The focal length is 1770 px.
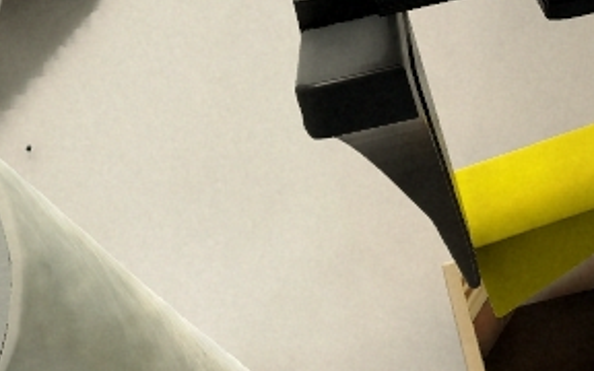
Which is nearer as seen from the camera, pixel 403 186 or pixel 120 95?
pixel 403 186

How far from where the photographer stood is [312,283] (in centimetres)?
57.1

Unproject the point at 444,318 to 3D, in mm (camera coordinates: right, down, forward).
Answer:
(47, 42, 560)

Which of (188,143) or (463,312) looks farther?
(188,143)

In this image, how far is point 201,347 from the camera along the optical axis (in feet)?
1.437

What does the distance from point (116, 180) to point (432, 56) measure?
0.371 feet

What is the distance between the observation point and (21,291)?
28.8 cm

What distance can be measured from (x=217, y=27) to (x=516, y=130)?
0.108 m

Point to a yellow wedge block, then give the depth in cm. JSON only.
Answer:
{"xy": [557, 223], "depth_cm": 42.2}

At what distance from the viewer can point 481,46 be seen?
584 millimetres

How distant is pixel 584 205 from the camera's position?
1.386ft

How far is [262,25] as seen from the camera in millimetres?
599

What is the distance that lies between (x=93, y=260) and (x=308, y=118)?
54 mm

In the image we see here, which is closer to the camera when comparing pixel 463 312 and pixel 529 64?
pixel 463 312

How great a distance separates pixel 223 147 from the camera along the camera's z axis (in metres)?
0.589

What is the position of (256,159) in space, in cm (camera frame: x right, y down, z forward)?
(-1.3, -0.9, 58.6)

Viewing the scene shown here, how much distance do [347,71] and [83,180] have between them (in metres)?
0.284

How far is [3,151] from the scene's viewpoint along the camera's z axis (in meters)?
0.603
